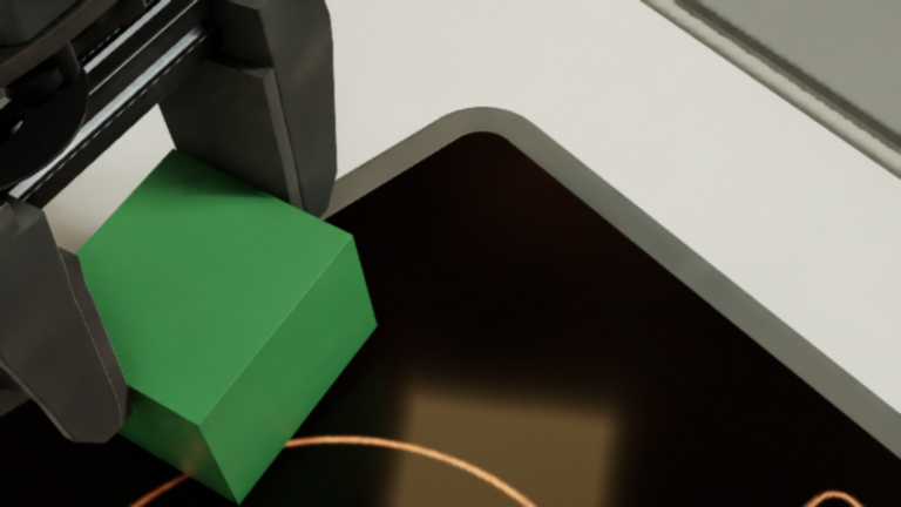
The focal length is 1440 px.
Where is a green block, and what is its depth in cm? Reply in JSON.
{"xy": [214, 278], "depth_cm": 21.9}
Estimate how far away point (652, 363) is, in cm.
23.9
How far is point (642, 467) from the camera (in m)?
0.23
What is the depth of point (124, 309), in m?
0.22
